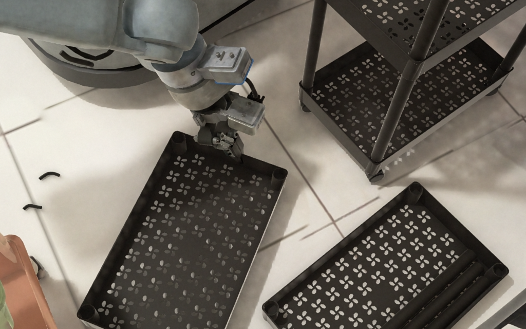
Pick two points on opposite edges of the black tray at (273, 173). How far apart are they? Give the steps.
True span: about 19.7 cm
Opposite edges: (125, 222), (248, 273)
Span in the image = sqrt((248 - 125)^2 + (273 - 222)^2) = 133 px
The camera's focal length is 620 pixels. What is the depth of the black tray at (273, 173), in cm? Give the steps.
Distance = focal length * true span / span in the image = 620 * 19.7 / 133 = 91.8 cm
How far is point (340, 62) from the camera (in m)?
1.06
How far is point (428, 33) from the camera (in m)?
0.69
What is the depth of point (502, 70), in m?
1.05
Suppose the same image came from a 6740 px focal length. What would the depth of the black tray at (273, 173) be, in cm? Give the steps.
Distance = focal length * true span / span in the image = 6740 * 19.7 / 133 = 998.3 cm
